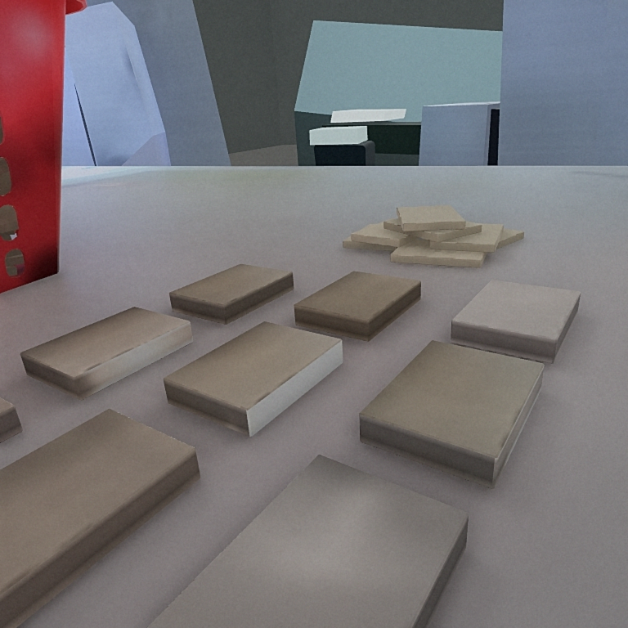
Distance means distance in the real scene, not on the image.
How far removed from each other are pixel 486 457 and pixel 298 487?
0.149 feet

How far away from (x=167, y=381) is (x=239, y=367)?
0.077 ft

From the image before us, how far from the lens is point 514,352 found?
0.180 meters

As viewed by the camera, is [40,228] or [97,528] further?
[40,228]

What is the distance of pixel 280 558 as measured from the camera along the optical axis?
3.67 inches

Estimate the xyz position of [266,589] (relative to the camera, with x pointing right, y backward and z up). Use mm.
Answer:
(-8, -87, -49)

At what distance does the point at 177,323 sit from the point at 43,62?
0.183 metres

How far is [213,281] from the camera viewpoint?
9.91 inches

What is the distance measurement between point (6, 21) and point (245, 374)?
0.757 ft

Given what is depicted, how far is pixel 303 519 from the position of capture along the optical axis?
0.102m

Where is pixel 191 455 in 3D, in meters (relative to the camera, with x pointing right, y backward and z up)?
(-0.031, -0.125, -0.036)

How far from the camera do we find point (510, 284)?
22.0cm

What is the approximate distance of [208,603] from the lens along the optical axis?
8.5 cm

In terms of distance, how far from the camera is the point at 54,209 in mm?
305

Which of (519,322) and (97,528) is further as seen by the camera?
(519,322)

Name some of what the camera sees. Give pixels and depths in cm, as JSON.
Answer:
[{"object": "light grey tile", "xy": [491, 326], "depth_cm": 18.2}, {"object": "beige tile", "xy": [491, 406], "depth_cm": 13.5}]

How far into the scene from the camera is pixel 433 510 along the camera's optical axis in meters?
0.102
